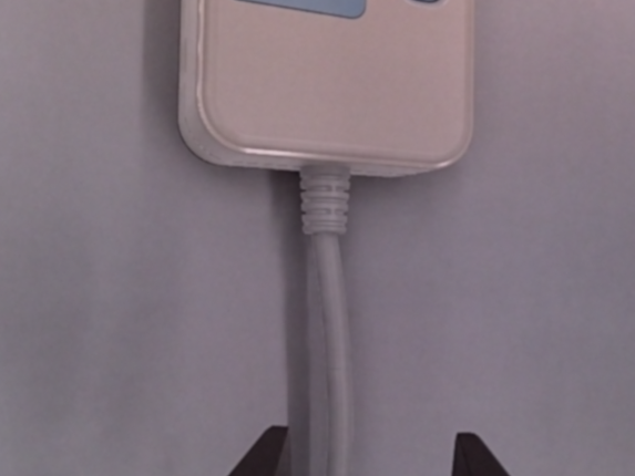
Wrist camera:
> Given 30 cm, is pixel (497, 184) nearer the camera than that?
yep
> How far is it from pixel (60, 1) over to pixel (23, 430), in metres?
0.100 m
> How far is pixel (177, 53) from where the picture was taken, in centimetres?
18.5 cm
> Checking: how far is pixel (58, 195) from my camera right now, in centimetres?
17.4 cm
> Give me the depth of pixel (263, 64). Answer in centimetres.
16.3 cm
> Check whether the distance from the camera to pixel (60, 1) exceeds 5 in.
yep
